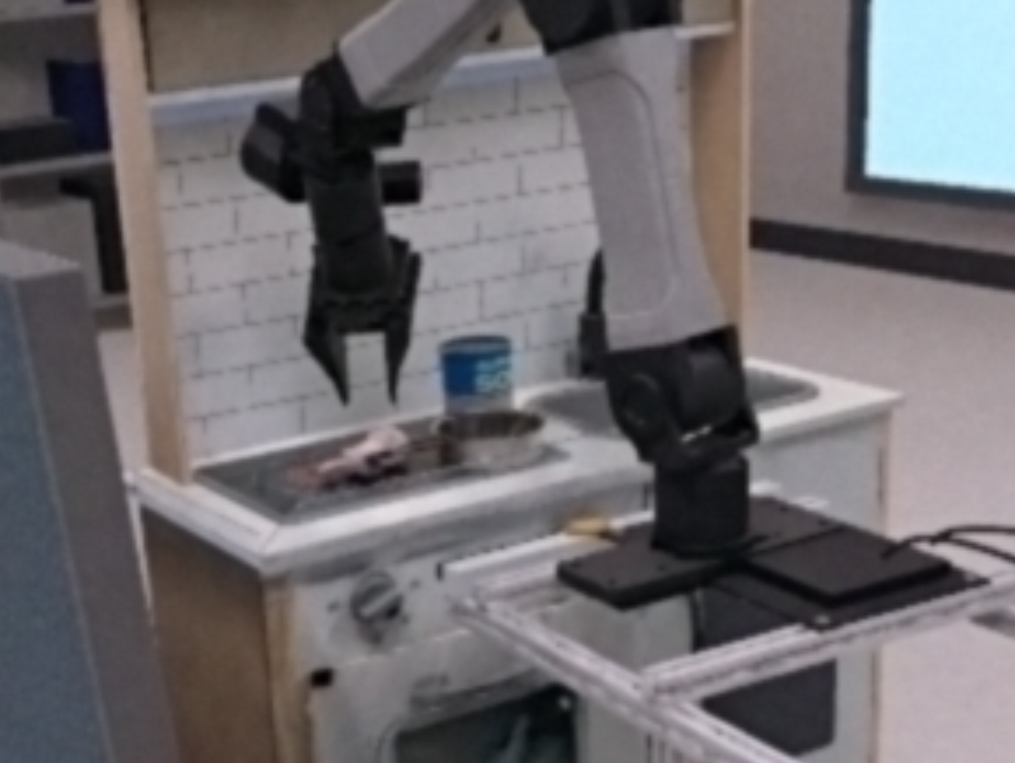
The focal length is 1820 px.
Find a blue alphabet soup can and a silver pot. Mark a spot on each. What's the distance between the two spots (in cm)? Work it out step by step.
Blue alphabet soup can: pixel (477, 379), depth ≈ 158.2 cm
Silver pot: pixel (470, 435), depth ≈ 158.9 cm
Gap across the image ≈ 4.8 cm
Depth gap = 158.9 - 158.2 = 0.7 cm
Total distance = √(gap across the image² + depth gap²) = √(4.8² + 0.7²) = 4.9 cm
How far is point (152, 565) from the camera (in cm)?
163.3
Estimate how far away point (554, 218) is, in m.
1.740
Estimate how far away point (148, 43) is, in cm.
143.8
